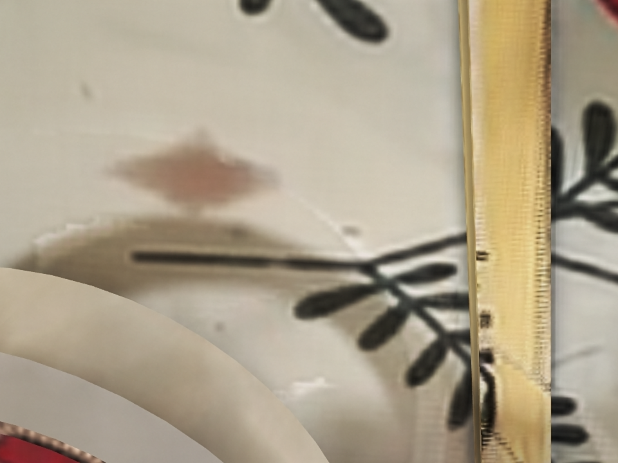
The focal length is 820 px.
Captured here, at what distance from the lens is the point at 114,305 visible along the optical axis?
3.66 inches

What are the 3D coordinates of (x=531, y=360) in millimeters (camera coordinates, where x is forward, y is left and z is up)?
(136, -37, -21)

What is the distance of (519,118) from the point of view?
0.124 m

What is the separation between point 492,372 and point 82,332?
2.97 inches

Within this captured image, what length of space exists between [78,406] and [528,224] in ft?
0.253

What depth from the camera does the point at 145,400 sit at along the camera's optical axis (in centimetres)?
8.0

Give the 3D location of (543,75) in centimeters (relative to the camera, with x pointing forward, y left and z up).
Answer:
(12.2, -3.5, 2.3)

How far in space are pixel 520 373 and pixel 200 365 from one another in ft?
0.217

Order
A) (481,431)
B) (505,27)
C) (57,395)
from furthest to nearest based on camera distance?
1. (481,431)
2. (505,27)
3. (57,395)

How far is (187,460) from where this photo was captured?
8.1cm

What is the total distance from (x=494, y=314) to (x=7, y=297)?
7.7 cm

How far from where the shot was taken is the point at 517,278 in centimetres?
13.2

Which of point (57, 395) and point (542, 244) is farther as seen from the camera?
point (542, 244)

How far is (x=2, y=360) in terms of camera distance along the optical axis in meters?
0.078

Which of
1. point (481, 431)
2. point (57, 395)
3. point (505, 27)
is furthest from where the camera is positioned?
point (481, 431)

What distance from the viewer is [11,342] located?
0.080 meters

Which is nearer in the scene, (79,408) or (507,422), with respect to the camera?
(79,408)

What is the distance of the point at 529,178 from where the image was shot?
0.415 feet

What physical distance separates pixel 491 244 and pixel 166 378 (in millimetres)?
64

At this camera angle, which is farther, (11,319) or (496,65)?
(496,65)

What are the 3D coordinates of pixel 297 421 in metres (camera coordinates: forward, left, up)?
(0.098, 0.001, -0.023)

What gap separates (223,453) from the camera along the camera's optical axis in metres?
0.081
